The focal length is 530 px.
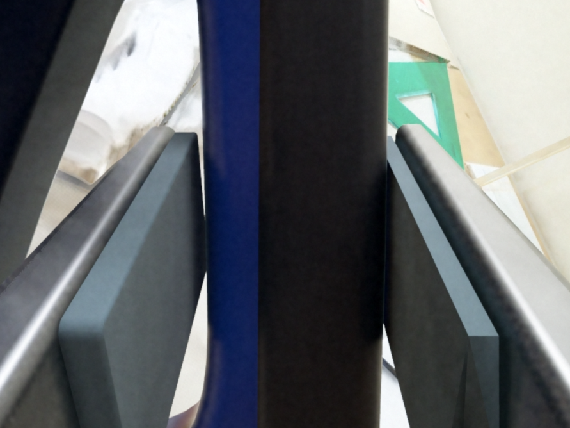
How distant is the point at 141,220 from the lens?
50 millimetres

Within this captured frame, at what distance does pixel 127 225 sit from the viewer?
4.9cm

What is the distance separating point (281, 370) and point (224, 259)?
0.015 m

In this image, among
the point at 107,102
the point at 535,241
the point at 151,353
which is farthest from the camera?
the point at 535,241

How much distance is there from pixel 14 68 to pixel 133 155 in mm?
22

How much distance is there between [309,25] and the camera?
0.060 meters

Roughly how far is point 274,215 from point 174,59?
29.6 centimetres

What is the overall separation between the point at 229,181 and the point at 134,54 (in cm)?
27.9

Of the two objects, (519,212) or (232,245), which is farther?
(519,212)

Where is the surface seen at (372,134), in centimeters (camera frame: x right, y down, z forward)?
(1.0, -0.9, 6.1)

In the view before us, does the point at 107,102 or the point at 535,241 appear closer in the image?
the point at 107,102

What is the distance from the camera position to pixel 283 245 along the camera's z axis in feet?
0.207

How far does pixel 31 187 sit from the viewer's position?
8.0 cm

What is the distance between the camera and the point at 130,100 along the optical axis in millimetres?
289

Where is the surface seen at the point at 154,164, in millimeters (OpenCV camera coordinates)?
(-15, -6, 63)

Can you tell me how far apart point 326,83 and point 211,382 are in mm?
39

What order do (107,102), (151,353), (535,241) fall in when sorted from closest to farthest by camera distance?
(151,353)
(107,102)
(535,241)

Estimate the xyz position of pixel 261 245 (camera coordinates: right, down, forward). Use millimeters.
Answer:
(-3, 4, 64)

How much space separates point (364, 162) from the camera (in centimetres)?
6.2

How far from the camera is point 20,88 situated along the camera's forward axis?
7.0cm

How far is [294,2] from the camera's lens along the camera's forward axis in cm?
6.0

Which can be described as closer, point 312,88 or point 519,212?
point 312,88
